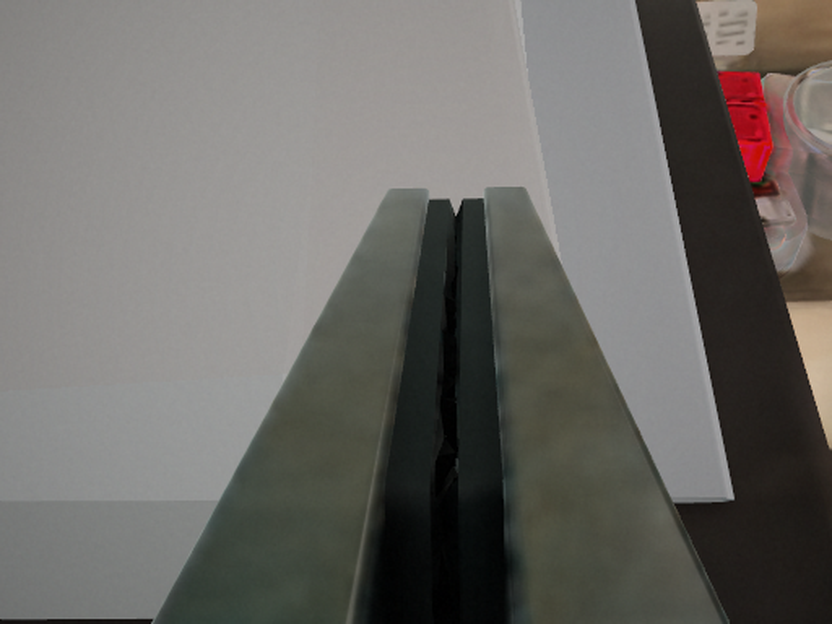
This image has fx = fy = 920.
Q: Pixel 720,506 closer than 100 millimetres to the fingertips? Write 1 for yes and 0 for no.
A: 1
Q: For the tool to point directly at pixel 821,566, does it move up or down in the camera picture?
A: down
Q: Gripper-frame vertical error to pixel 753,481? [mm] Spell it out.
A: twenty-nine millimetres down
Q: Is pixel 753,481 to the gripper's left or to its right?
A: right
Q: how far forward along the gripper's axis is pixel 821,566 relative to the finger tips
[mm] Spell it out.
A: seven millimetres
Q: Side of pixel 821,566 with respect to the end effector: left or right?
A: right
